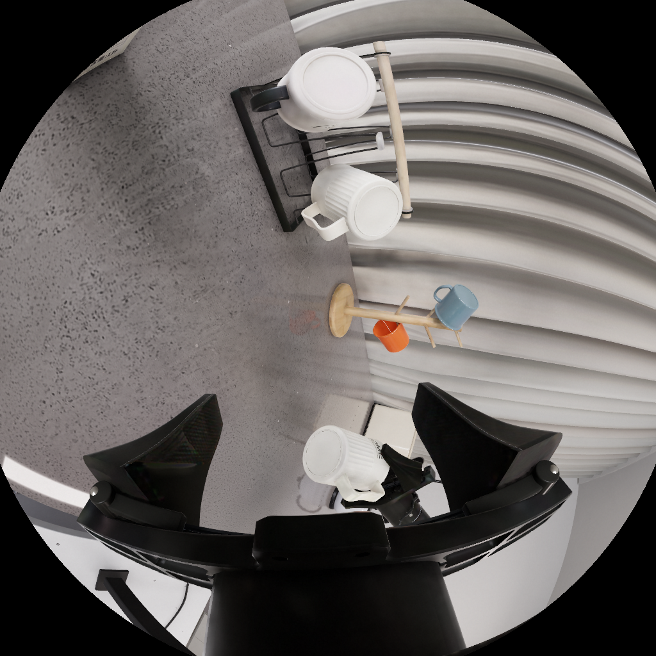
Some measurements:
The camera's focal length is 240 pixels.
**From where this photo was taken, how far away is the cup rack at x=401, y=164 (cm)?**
25.0 centimeters

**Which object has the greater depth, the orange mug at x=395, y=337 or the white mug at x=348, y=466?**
the orange mug

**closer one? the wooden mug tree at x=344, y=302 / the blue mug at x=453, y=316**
the blue mug

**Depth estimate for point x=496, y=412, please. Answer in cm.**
83.5 centimeters

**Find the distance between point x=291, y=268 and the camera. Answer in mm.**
380 millimeters

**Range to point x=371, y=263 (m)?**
0.632 meters

